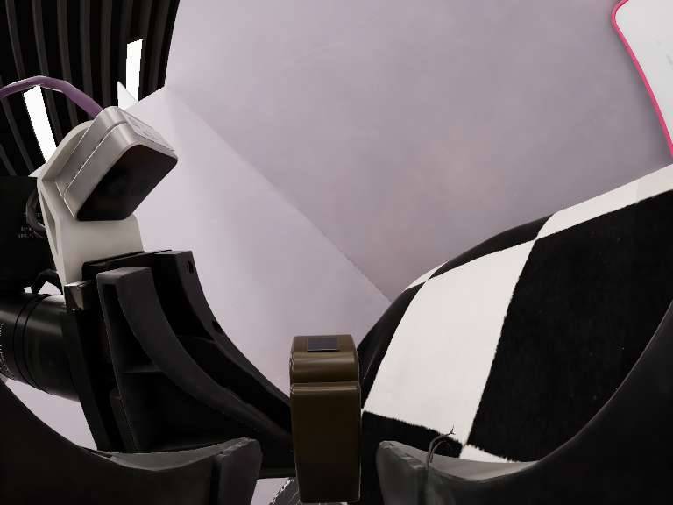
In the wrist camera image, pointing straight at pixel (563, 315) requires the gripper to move up.
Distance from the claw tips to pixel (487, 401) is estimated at 4 in.
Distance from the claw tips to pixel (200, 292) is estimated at 4 in.
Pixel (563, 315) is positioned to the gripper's right.
